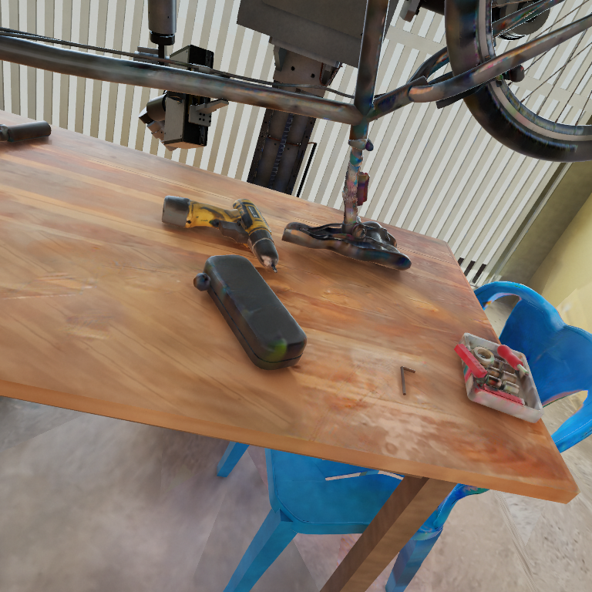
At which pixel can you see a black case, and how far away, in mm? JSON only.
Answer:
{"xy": [252, 297], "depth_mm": 717}

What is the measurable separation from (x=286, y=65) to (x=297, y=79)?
42 millimetres

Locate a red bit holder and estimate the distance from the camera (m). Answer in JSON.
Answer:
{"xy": [461, 348], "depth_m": 0.793}

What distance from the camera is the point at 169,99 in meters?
0.848

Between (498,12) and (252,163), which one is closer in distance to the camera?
(498,12)

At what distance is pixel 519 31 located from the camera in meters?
0.957

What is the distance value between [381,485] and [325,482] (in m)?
0.121

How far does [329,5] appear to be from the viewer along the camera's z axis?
96.0cm

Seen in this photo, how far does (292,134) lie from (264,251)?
676 millimetres

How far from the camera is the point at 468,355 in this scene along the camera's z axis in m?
0.783

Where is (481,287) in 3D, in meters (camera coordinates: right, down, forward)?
(0.435, -0.019, 1.147)

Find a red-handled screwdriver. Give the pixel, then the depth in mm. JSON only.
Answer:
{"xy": [511, 358], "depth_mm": 793}

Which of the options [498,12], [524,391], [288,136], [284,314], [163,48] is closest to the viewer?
[284,314]

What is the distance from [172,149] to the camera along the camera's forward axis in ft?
3.295

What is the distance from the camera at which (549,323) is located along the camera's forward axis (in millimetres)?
1036

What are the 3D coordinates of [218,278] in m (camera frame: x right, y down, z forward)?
(-0.116, -0.026, 0.732)

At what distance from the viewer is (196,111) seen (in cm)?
79.7

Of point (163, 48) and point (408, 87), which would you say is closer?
point (408, 87)

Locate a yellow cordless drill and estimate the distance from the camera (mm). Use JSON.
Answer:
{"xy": [237, 223], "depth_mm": 893}

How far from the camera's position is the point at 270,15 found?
0.984 meters

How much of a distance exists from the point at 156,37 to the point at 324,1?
453 mm
